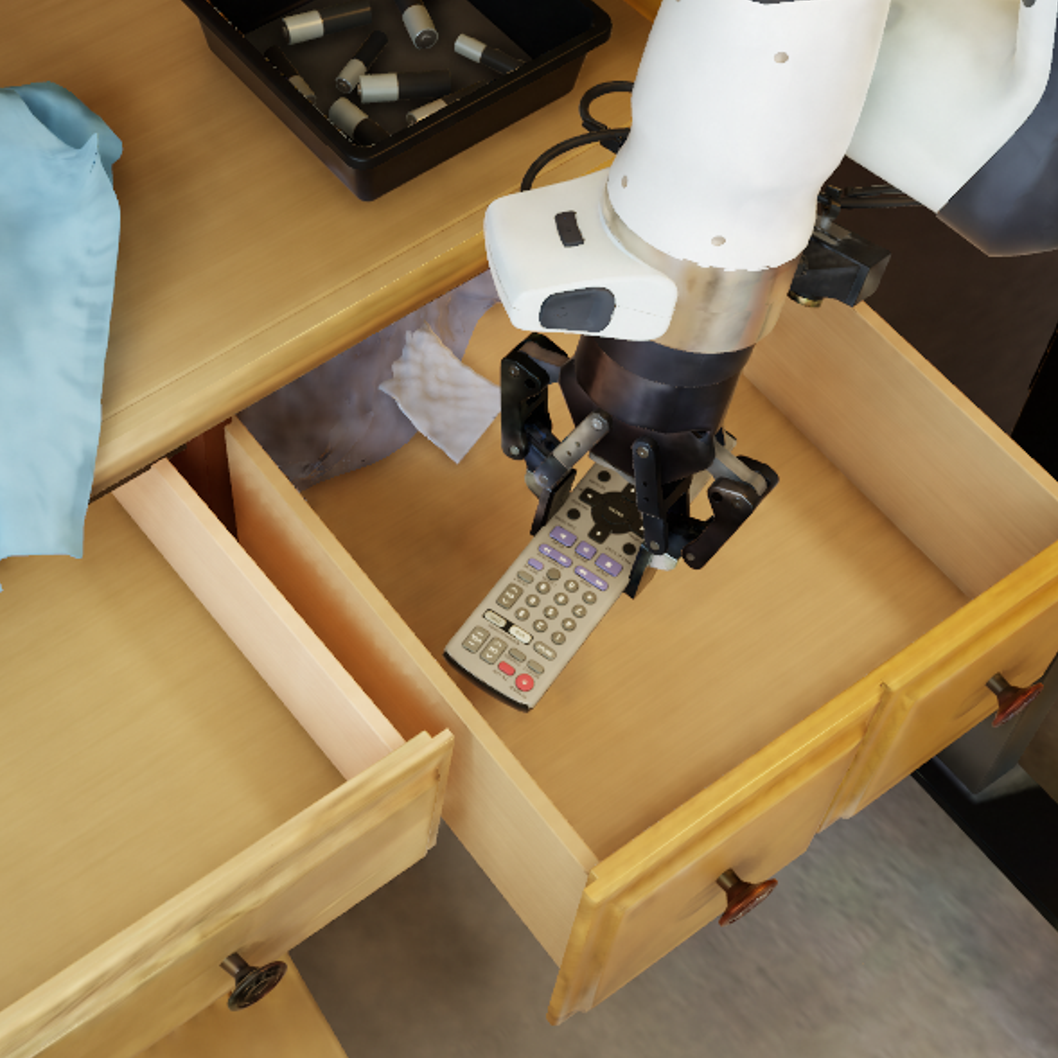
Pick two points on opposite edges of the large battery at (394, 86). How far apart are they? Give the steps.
Physical span ≈ 5.0 cm
Edges: (357, 89), (450, 82)
Span in pixels = √((450 − 357)² + (89 − 82)²) = 93 px
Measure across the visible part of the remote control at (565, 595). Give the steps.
Physical span ≈ 5.2 cm
Edges: (517, 557), (599, 621)
Span in pixels = √((599 − 517)² + (621 − 557)²) = 104 px
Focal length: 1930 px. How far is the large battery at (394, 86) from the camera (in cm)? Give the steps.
Depth = focal length × physical span ÷ span in pixels = 1930 × 5.0 ÷ 93 = 103.8 cm
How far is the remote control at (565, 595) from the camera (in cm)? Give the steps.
Depth = focal length × physical span ÷ span in pixels = 1930 × 5.2 ÷ 104 = 96.5 cm
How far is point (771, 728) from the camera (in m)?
1.036
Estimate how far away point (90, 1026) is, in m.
0.815
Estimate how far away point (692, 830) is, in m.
0.851
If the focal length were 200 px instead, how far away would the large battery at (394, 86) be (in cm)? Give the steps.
Depth = focal length × physical span ÷ span in pixels = 200 × 5.0 ÷ 93 = 10.8 cm
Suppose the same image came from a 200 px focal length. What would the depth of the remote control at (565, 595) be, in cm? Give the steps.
Depth = focal length × physical span ÷ span in pixels = 200 × 5.2 ÷ 104 = 10.0 cm
